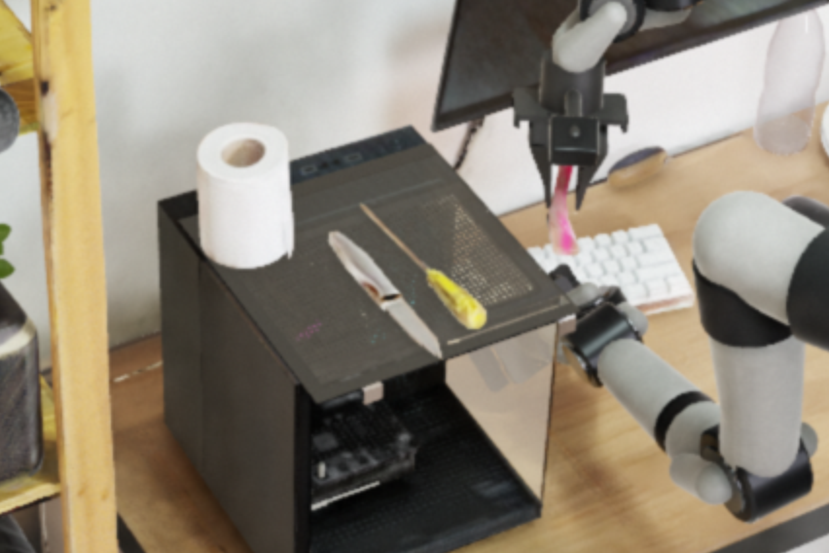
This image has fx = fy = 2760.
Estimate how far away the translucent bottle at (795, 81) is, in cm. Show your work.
Actual span ≈ 6.3 cm
Opposite edges: (763, 76), (818, 86)
Span in the image = √((818 - 763)² + (86 - 76)²) = 56 px
Distance from the camera = focal length × actual span / span in the image = 2760 × 6.3 / 56 = 310.5 cm
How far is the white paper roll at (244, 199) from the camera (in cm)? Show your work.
Actual span ≈ 13.1 cm
Opposite edges: (239, 122), (249, 268)
Span in the image = √((249 - 239)² + (268 - 122)²) = 146 px
Distance from the camera = focal length × actual span / span in the image = 2760 × 13.1 / 146 = 247.6 cm
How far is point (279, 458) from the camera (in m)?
2.457
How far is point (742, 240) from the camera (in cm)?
212.4
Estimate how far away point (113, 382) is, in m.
2.784
